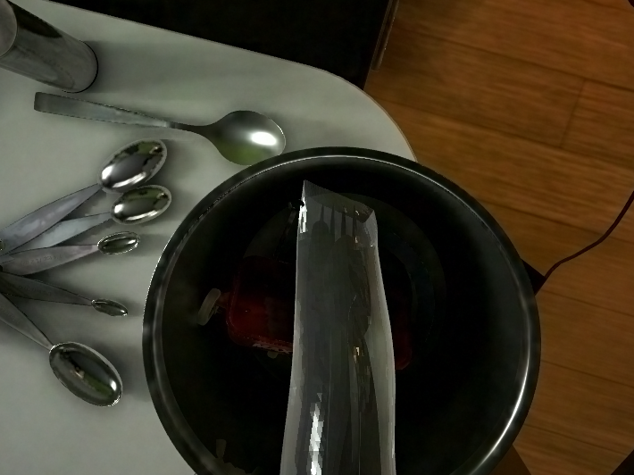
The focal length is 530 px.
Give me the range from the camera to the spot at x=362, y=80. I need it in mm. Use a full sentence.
From the lens, the spot at x=362, y=80 is about 543mm away.
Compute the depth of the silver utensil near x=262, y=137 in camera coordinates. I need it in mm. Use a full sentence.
In this image, the depth of the silver utensil near x=262, y=137 is roughly 315mm.
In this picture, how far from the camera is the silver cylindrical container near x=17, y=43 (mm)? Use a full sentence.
The picture puts the silver cylindrical container near x=17, y=43 at a depth of 248mm.
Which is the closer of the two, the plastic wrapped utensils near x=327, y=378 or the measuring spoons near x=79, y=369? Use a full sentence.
Of the measuring spoons near x=79, y=369 and the plastic wrapped utensils near x=327, y=378, the one nearer the lens is the plastic wrapped utensils.
